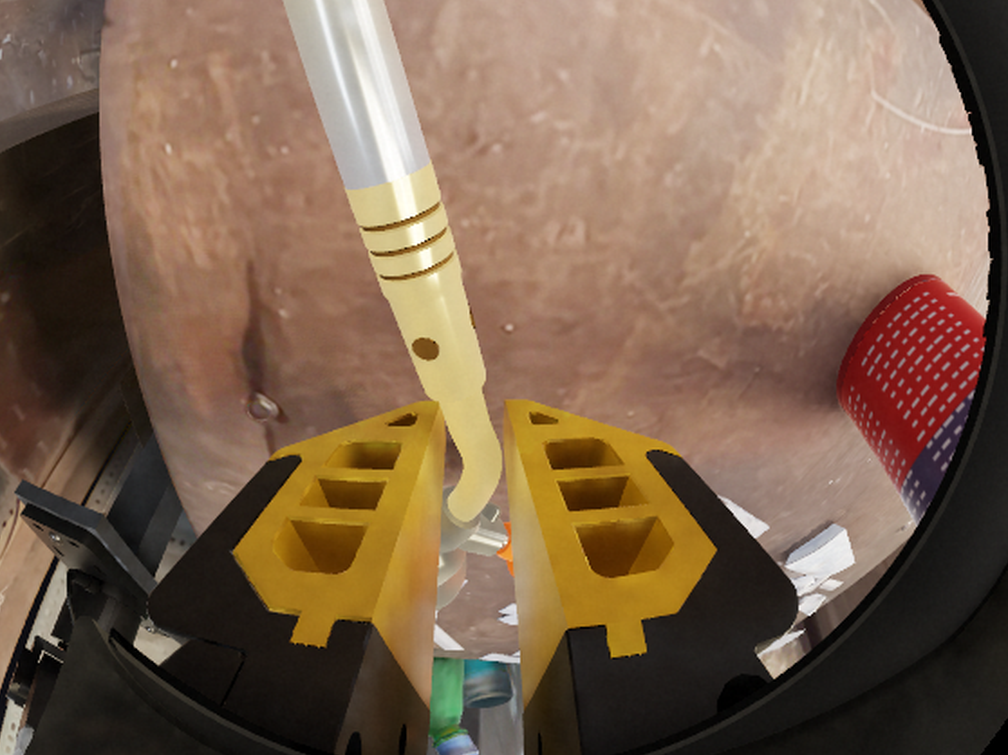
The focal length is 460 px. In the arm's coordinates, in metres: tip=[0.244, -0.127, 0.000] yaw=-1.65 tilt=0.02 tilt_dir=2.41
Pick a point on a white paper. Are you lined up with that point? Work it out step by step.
White paper: at (835, 557)
Spot straight below the gripper: (472, 340)
Gap right in the image ~ 0.222 m
Gap up in the image ~ -0.161 m
Image right, in the arm's axes = (cos(yaw), sin(yaw)) = (cos(-1.65), sin(-1.65)) = (-0.079, -0.997)
Image up, in the arm's axes = (-sin(yaw), cos(yaw)) = (0.997, -0.079)
Move = gap right * image right + gap up * image up = 0.222 * (-0.079, -0.997) + (-0.161) * (0.997, -0.079) = (-0.178, -0.209) m
New position = tip + move = (0.244, -0.127) + (-0.178, -0.209) = (0.066, -0.336) m
Distance to move = sqrt((-0.178)**2 + (-0.209)**2) = 0.275 m
Lined up (within 0.02 m)? 0.275 >= 0.02, so no
